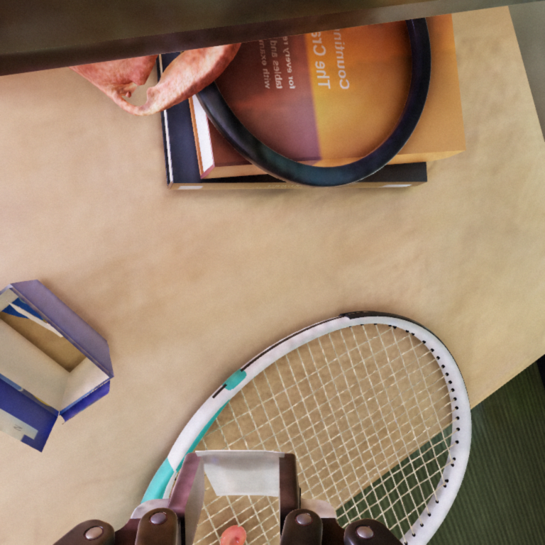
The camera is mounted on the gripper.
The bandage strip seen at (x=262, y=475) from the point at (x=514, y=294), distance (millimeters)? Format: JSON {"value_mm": 449}
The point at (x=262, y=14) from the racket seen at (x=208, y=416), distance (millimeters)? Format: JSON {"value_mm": 287}
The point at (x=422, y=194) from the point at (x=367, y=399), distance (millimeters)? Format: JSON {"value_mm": 230}
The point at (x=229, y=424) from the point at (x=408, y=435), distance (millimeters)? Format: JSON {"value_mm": 208}
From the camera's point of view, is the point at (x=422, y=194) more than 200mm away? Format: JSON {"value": true}
